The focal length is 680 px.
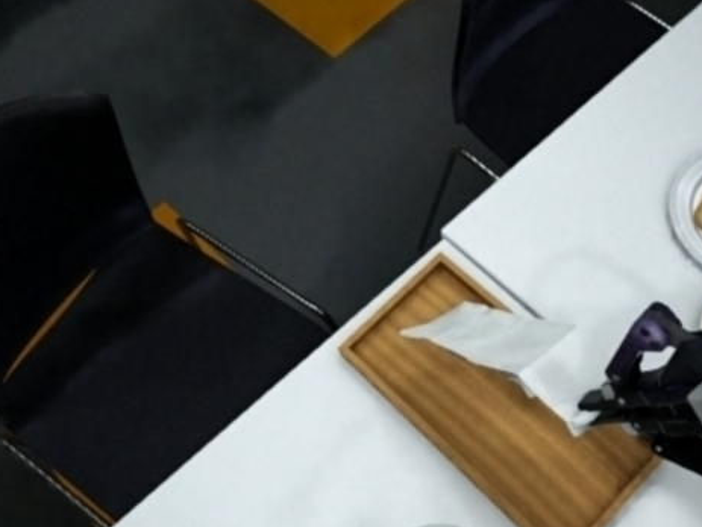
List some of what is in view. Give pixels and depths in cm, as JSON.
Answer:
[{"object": "white paper napkin", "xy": [534, 353], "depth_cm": 52.8}, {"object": "wooden tray", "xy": [391, 305], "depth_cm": 74.2}]

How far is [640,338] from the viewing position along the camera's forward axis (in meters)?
0.419

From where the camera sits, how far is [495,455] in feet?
2.216

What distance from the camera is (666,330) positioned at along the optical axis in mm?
414

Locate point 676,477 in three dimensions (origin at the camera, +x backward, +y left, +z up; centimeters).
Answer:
(-65.5, -32.2, -21.2)

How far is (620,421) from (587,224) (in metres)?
0.366

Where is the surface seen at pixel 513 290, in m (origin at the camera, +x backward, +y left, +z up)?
(-0.761, -0.183, -0.030)

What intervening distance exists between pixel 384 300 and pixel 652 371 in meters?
0.361

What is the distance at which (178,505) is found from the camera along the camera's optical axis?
2.281ft

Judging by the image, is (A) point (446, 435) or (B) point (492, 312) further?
(A) point (446, 435)

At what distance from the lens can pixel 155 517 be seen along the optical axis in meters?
0.692

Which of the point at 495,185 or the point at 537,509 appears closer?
the point at 537,509

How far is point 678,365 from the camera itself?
1.350ft

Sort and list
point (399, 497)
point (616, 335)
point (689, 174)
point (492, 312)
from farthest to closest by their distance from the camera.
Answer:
point (689, 174)
point (616, 335)
point (399, 497)
point (492, 312)

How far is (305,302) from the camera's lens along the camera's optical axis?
110.5cm

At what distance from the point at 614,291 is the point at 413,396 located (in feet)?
0.834

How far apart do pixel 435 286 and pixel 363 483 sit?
9.10 inches

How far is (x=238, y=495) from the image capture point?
69.3cm
